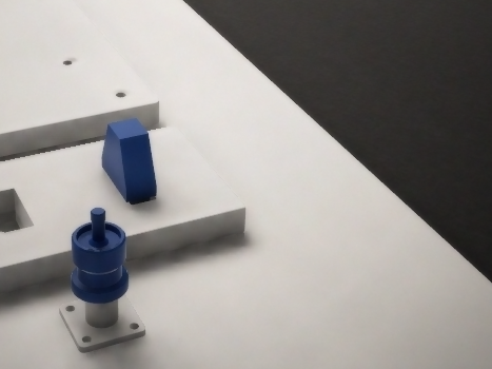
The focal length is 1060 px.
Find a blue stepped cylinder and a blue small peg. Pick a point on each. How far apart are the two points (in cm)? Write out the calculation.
Blue stepped cylinder: pixel (104, 275), depth ≈ 25.2 cm
Blue small peg: pixel (132, 158), depth ≈ 29.5 cm
Difference in the image plane ≈ 2.6 cm
Depth difference = 29.5 - 25.2 = 4.3 cm
Total distance = sqrt(difference in the image plane^2 + depth difference^2) = sqrt(2.6^2 + 4.3^2) = 5.0 cm
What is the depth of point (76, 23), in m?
0.401
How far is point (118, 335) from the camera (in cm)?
25.9
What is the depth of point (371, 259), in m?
0.290
